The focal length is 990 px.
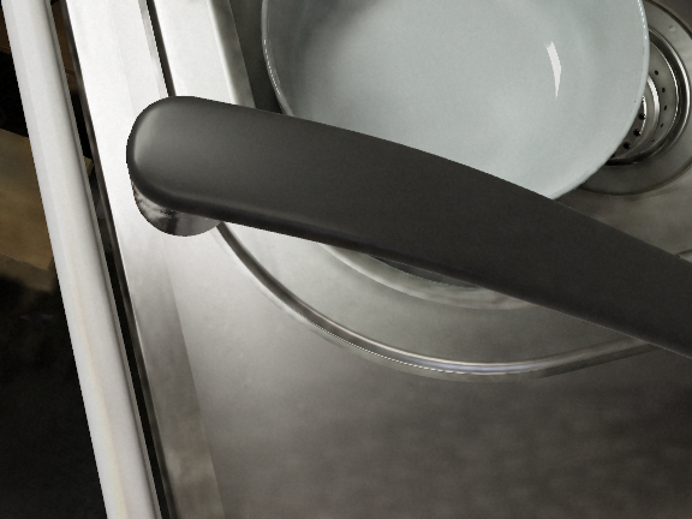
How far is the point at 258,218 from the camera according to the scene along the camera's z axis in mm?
192

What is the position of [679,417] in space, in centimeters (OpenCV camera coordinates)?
(11.1, 5.3, 33.4)

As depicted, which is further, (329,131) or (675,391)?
(675,391)

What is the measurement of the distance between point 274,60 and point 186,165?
273mm

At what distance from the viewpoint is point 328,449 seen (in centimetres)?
31.9

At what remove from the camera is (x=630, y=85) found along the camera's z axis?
0.460 m

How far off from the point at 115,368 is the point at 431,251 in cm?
10.0

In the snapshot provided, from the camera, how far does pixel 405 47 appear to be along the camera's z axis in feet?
1.650

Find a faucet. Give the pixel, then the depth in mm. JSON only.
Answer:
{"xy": [403, 206], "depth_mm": 199}

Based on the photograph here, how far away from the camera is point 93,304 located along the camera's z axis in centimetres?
25.9

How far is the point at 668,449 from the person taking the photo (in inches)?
13.03

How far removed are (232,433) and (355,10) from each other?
26.6 centimetres

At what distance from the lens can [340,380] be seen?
0.325m

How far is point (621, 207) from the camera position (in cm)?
50.7

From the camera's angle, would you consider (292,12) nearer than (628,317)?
No

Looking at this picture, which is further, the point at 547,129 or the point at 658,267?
the point at 547,129

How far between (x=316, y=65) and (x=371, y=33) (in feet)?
0.112

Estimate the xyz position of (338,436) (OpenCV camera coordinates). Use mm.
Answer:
(-3, 57, 320)
